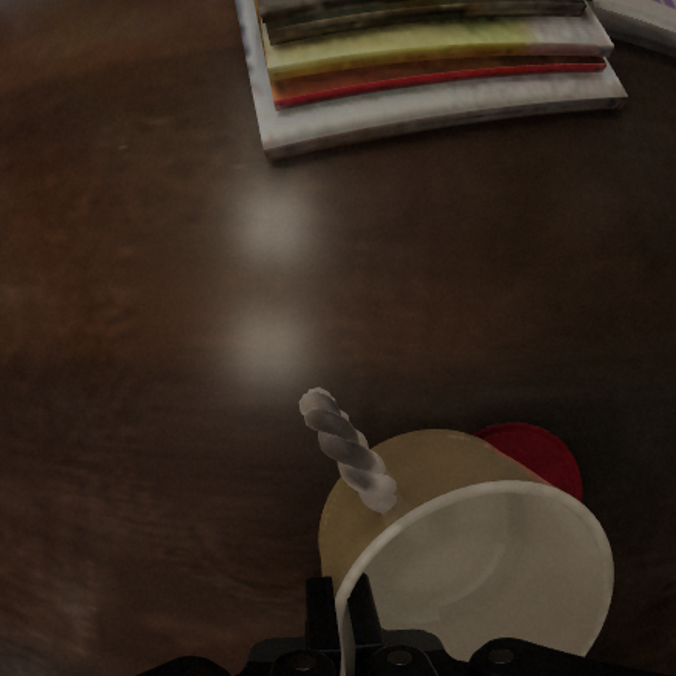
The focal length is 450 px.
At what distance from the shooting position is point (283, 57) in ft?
0.658

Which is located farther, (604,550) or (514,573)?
(514,573)

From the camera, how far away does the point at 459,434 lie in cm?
17.6

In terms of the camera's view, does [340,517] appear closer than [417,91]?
Yes

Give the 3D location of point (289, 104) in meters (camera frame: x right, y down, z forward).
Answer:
(-0.025, -0.123, 0.214)

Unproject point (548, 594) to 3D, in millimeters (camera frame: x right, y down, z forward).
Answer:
(75, 92, 130)

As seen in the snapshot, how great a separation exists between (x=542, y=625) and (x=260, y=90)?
28.1 centimetres

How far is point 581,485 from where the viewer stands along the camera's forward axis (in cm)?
20.4

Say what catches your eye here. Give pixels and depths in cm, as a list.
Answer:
- red book (315,88): 21.0 cm
- thin book (451,43): 19.9 cm

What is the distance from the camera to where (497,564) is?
173mm

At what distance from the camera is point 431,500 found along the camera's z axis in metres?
0.101

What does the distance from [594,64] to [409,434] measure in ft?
0.804

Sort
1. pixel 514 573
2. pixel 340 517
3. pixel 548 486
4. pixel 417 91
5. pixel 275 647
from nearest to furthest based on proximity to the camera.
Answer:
pixel 275 647 < pixel 548 486 < pixel 340 517 < pixel 514 573 < pixel 417 91

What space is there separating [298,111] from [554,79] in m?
0.159

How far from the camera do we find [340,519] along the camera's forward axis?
136 millimetres

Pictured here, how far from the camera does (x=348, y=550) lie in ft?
0.363

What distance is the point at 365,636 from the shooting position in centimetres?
8.1

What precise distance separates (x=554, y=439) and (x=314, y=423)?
15.3 cm
